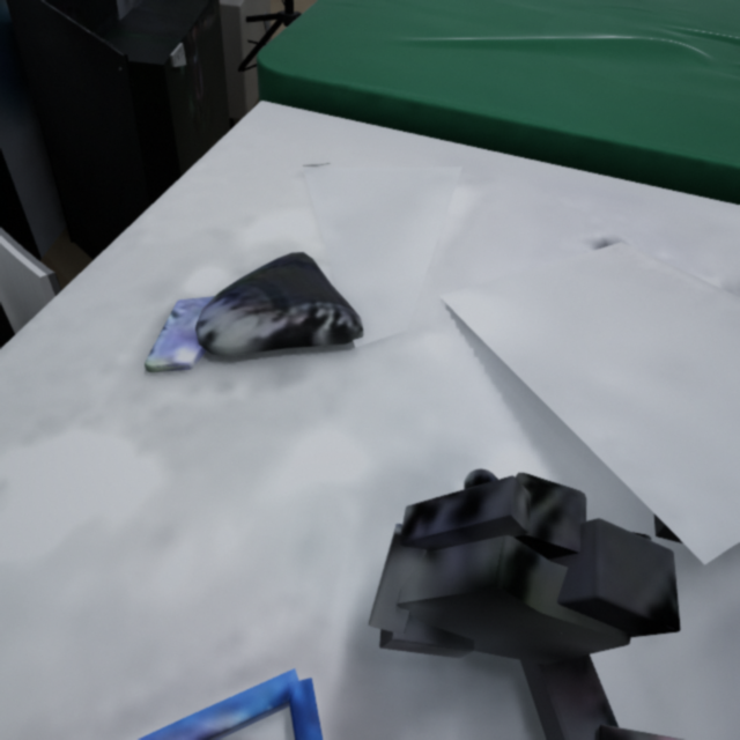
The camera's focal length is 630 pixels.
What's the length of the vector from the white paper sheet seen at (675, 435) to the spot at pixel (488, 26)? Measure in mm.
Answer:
707 millimetres
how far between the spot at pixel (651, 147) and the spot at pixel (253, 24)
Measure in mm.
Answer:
1762 millimetres
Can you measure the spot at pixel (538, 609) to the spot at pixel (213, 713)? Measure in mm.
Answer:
144 millimetres
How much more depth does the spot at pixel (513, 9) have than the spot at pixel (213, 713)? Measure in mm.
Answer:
644 millimetres
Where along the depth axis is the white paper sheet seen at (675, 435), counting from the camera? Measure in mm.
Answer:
367 millimetres
